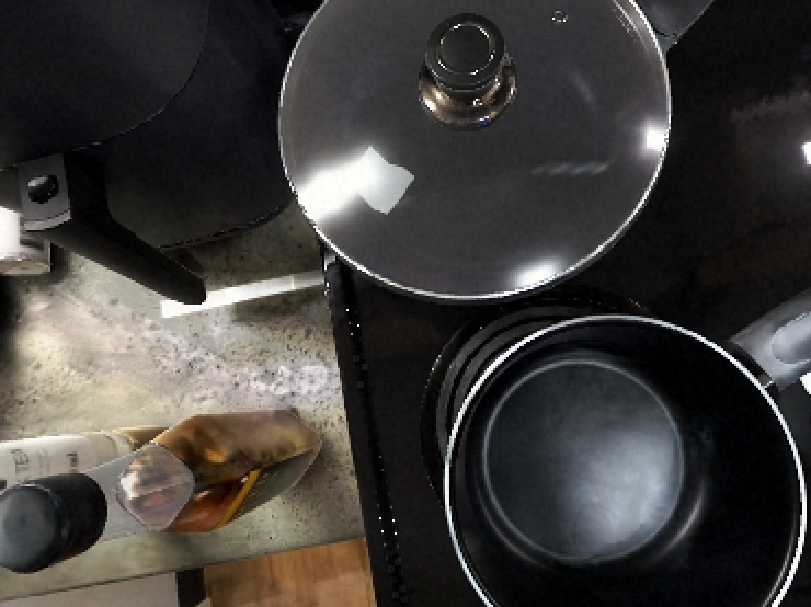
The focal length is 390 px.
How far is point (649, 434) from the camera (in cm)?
29.1
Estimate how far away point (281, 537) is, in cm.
36.8
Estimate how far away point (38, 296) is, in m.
0.416
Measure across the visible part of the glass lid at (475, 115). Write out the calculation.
Real size ≈ 26.2 cm
Edges: (278, 115), (670, 115)
Size in pixels = 670 − 278 = 392 px
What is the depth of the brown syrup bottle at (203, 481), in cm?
26.2
